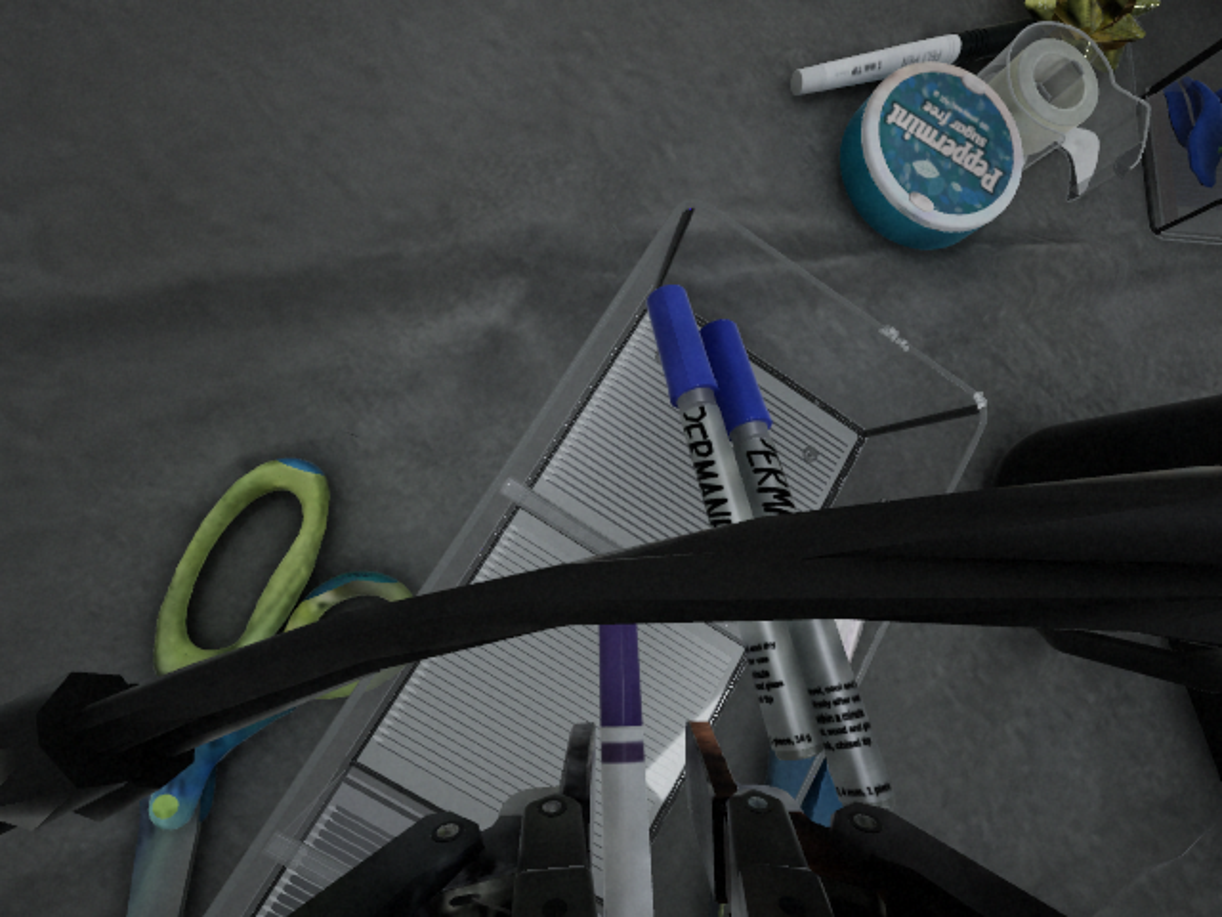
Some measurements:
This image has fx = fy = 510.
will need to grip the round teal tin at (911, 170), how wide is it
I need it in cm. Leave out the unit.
8.0

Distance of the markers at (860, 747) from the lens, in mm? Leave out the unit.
138

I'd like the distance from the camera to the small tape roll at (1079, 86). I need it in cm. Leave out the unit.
23.8

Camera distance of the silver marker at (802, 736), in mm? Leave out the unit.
142

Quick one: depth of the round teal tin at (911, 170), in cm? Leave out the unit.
21.9

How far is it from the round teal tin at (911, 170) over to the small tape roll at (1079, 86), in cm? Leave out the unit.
10.5

